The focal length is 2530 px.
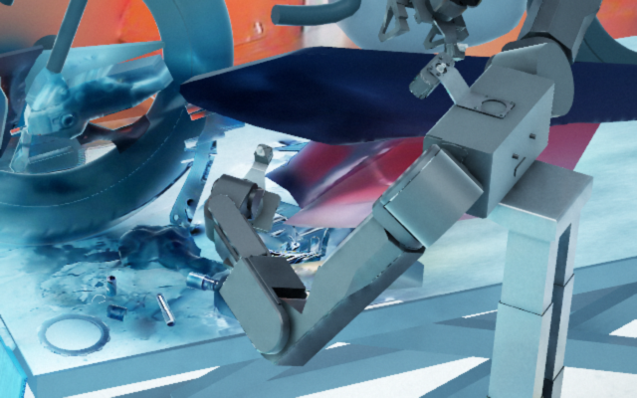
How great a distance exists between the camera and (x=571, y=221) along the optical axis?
393.8cm

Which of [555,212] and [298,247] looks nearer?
[555,212]

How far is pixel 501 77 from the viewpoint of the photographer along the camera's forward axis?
3995 millimetres

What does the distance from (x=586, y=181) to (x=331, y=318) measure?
0.456m

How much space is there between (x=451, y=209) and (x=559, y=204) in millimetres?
245

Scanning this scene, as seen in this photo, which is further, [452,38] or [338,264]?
[452,38]

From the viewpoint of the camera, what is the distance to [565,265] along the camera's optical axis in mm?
4024

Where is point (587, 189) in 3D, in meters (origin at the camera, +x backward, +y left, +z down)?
(-3.971, -0.422, -0.015)

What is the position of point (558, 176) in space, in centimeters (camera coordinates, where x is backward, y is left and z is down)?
(-397.3, -37.7, -3.5)

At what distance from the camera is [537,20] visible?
413.8cm

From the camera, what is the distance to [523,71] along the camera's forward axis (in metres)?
4.040

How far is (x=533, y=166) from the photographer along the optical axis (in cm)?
399.4

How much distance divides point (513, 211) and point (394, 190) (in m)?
0.240

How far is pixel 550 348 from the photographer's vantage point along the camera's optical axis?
4112 millimetres

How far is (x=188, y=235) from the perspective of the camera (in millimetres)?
4430

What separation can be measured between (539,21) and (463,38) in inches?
7.18
